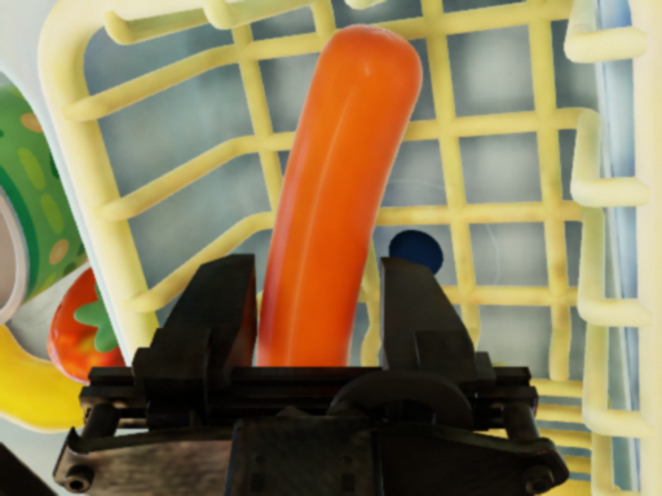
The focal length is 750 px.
Q1. quick q: the spot at pixel (97, 370) under 30 cm from the cam?
A1. Yes.

Q2. How far are the yellow dish rack at (649, 114) and the spot at pixel (321, 495) from each other? Reply in plain English.
A2. 8.4 cm or so.

Q3. Who's closer to the camera, the toy sausage at (334, 142) or the spot at pixel (3, 140)? Reply in plain English.
A3. The toy sausage at (334, 142) is closest.

